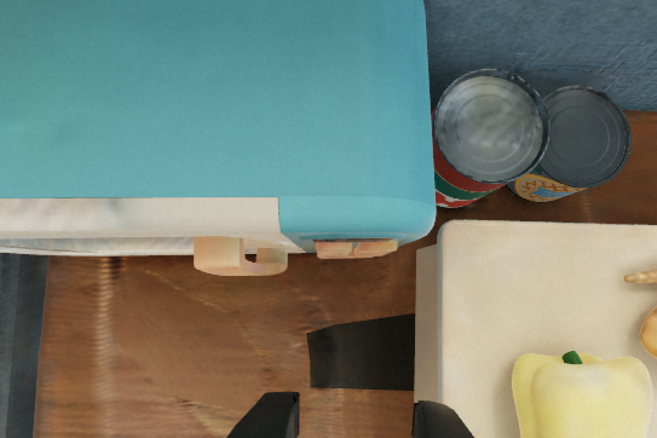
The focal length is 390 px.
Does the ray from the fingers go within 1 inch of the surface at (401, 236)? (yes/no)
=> No.
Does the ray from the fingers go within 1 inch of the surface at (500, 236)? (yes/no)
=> No.
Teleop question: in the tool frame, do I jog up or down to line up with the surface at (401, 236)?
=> It's up in the gripper's frame.
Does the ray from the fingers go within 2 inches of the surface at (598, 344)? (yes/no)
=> No.
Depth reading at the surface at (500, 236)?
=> Roughly 7.2 inches.
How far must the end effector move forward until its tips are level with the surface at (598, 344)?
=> 1.8 inches more.
